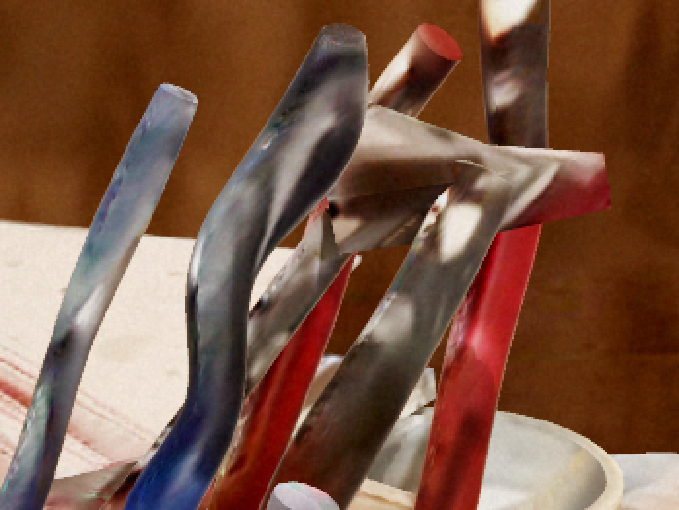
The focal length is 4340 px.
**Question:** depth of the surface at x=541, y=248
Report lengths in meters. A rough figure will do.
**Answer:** Around 1.6 m

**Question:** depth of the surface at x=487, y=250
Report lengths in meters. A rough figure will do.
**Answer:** Around 0.9 m

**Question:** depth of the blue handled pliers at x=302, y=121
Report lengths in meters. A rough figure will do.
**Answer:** Around 0.8 m

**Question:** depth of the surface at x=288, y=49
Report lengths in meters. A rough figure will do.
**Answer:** Around 1.5 m

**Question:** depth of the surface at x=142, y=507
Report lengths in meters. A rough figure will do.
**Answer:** Around 0.8 m

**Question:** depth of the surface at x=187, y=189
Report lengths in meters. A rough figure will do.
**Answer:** Around 1.6 m

